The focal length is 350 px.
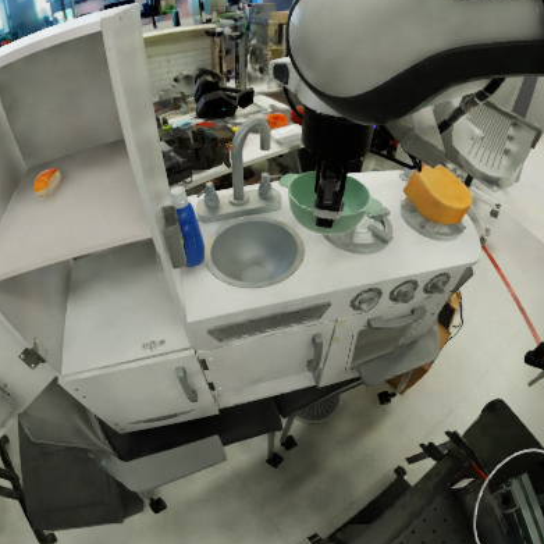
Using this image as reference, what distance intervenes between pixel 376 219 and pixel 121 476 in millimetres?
665

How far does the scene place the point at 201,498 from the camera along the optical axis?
1004 millimetres

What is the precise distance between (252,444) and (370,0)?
4.189 feet

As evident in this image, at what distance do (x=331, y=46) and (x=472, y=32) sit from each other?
6.5 centimetres

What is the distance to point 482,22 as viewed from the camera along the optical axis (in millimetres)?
93

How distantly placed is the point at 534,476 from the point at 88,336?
33.33 inches

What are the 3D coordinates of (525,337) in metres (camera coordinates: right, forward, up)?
(1.328, 1.445, -0.305)

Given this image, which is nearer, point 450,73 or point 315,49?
point 450,73

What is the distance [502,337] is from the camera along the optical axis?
4.748ft

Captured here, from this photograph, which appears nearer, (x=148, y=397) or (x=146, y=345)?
(x=146, y=345)

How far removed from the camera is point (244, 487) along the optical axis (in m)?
1.037

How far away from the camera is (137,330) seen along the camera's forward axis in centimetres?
55.6

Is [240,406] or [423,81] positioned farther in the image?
[240,406]

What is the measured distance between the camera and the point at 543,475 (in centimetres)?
40.6

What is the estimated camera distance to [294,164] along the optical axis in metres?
1.744

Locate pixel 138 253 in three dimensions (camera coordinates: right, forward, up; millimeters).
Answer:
(-276, 680, 42)

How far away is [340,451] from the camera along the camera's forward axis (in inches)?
44.26
